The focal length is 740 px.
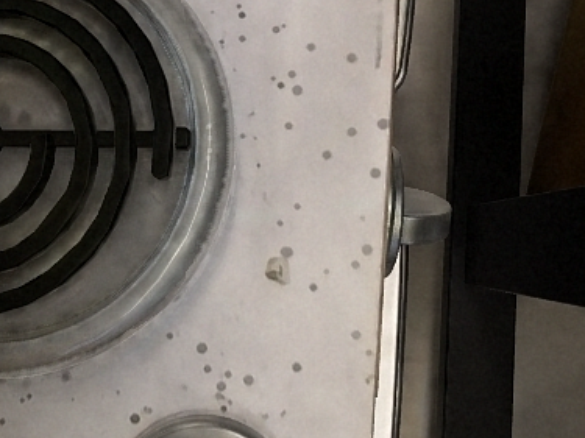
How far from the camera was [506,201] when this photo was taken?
633mm

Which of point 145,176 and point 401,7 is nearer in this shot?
point 145,176

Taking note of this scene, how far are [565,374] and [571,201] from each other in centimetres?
34.5

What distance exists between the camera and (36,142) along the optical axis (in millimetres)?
198

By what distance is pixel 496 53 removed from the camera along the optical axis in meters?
0.754

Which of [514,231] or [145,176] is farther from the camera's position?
[514,231]

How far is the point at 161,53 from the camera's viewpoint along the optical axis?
0.211 meters

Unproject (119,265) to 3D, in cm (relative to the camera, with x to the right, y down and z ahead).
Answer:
(-4.9, 1.3, 20.9)

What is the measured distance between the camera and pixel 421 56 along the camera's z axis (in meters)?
0.790

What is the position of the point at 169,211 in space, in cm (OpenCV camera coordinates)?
(-3.5, -0.2, 21.0)

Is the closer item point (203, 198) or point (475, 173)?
point (203, 198)

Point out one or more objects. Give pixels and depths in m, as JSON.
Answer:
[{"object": "oven knob", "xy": [417, 212], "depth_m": 0.257}]

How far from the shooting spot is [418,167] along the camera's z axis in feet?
2.581

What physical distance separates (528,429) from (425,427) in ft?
0.346

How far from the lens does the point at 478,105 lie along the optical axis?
2.463 feet

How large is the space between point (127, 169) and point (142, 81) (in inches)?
1.15

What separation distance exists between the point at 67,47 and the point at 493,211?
0.517m

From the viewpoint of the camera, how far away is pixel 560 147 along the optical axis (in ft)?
2.375
